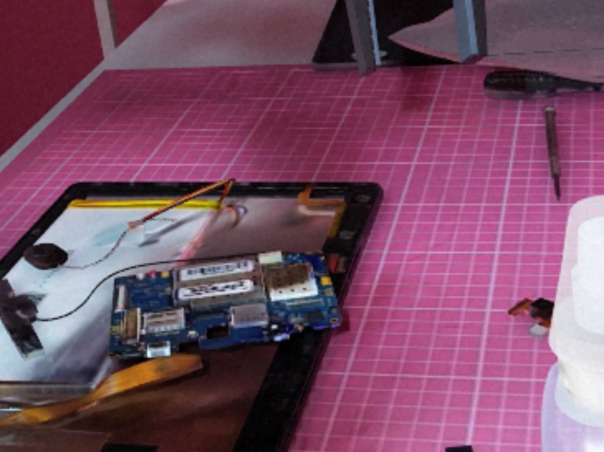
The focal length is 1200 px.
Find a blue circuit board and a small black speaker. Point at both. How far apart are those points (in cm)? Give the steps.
Blue circuit board: pixel (156, 330), depth ~ 47.9 cm
Small black speaker: pixel (45, 255), depth ~ 55.1 cm
Gap in the image plane ~ 6.5 cm
Depth gap = 55.1 - 47.9 = 7.2 cm
Straight-line distance = sqrt(gap in the image plane**2 + depth gap**2) = sqrt(6.5**2 + 7.2**2) = 9.7 cm
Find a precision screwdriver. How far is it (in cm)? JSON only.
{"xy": [555, 153], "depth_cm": 61.0}
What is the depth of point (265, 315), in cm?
48.1
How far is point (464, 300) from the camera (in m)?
0.501
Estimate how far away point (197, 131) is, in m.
0.710
